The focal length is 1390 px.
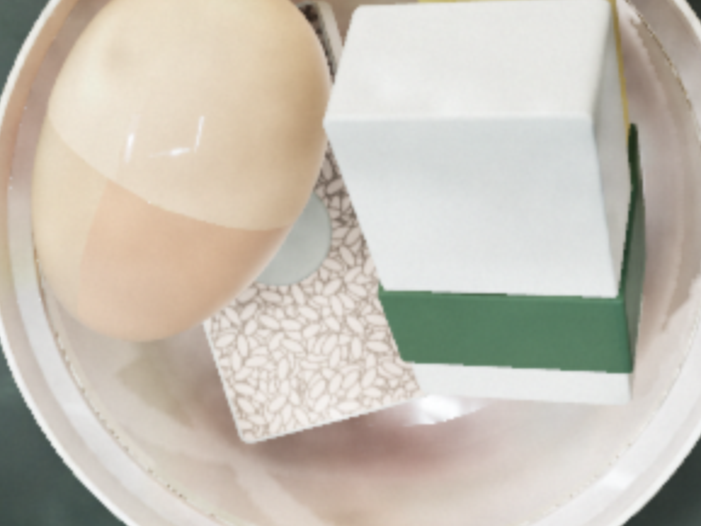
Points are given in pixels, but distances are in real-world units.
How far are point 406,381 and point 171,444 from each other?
4.3cm

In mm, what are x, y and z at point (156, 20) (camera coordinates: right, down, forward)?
(-27, -34, 196)

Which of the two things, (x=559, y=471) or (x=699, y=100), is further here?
(x=559, y=471)

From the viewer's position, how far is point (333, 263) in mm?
239

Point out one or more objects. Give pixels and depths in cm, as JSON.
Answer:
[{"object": "toy food", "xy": [146, 248], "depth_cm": 20.1}]

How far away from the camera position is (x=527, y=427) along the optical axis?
259mm

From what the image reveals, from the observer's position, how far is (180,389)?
262 mm

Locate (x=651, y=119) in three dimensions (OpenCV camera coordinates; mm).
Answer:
(53, -25, 248)

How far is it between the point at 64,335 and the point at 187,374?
42 millimetres

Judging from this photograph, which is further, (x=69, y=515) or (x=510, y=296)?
(x=69, y=515)

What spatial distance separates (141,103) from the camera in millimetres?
193

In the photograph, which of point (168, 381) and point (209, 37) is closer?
point (209, 37)

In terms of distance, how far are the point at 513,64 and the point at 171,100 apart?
0.155ft

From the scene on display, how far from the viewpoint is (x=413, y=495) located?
0.26m

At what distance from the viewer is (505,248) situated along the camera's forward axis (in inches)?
7.84

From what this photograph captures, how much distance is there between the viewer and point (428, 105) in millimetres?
181

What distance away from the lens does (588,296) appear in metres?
0.20
